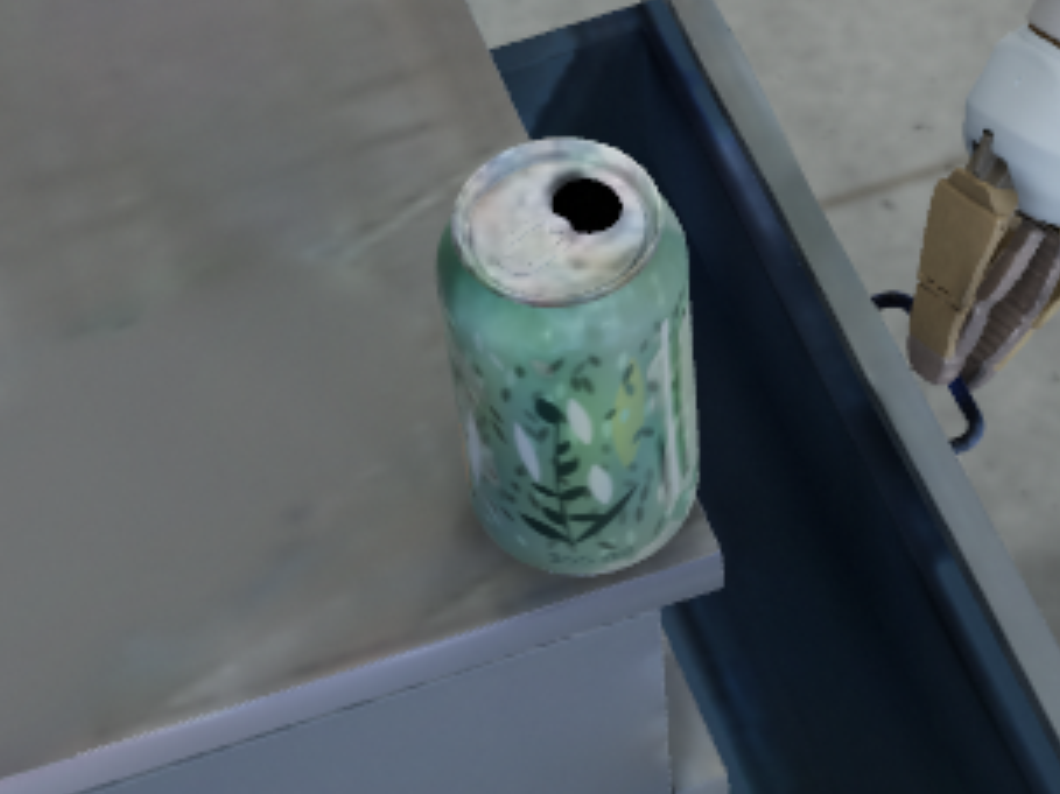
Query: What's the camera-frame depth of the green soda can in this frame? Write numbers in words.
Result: seven hundred forty-seven millimetres
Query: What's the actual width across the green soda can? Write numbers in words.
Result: sixty-four millimetres
